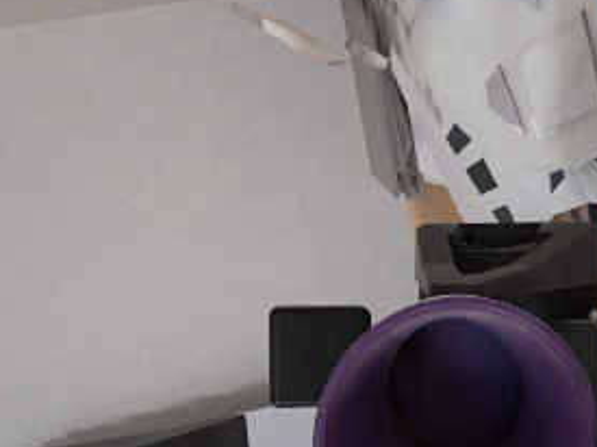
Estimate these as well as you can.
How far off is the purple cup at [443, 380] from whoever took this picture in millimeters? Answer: approx. 236 mm
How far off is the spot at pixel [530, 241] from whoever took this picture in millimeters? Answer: approx. 271 mm
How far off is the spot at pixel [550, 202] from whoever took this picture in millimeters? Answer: approx. 710 mm
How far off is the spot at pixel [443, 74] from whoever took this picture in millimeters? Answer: approx. 976 mm
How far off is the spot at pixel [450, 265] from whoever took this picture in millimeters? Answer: approx. 240 mm
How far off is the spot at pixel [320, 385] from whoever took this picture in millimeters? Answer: approx. 326 mm
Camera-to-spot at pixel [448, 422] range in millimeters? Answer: approx. 236 mm
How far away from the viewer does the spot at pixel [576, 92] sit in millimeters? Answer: approx. 553 mm
